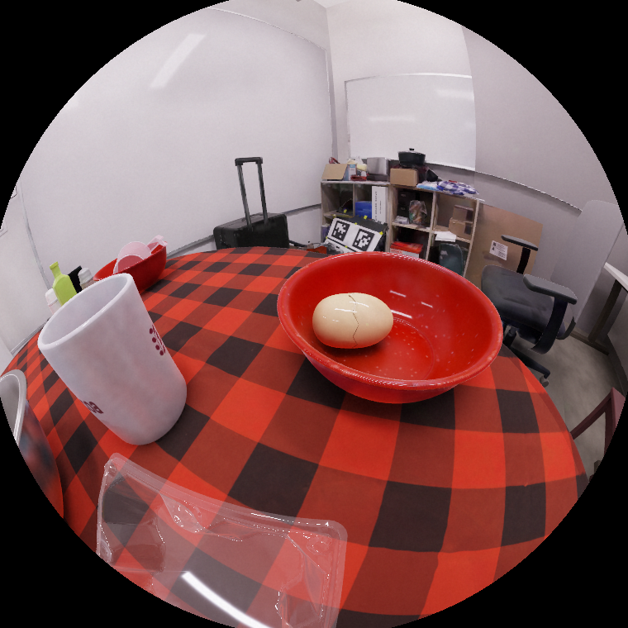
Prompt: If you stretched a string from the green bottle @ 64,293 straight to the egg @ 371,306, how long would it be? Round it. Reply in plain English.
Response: Estimated: 0.51 m.

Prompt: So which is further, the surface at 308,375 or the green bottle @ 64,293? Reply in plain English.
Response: I'd go with the green bottle @ 64,293.

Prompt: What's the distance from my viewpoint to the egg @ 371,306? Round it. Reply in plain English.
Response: Around 0.16 m.

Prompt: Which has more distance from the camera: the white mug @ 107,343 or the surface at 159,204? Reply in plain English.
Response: The farther one is the surface at 159,204.

